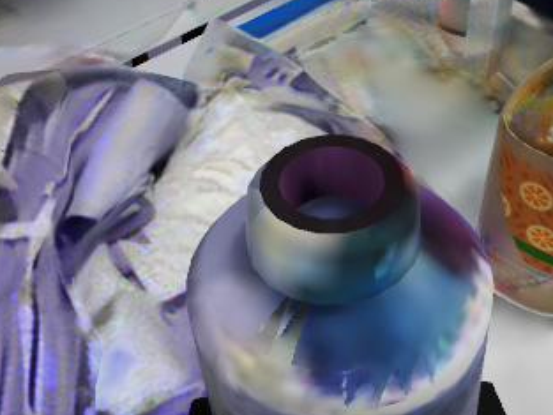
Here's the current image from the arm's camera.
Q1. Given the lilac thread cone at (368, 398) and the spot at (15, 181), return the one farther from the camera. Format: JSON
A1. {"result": "spot at (15, 181)"}

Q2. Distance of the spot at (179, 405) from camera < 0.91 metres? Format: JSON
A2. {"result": true}

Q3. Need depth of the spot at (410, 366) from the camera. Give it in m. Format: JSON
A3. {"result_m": 0.098}

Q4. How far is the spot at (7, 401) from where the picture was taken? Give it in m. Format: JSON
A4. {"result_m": 0.395}

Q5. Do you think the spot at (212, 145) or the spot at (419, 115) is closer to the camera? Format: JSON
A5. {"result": "spot at (212, 145)"}

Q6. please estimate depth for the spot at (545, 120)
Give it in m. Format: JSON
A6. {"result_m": 0.359}

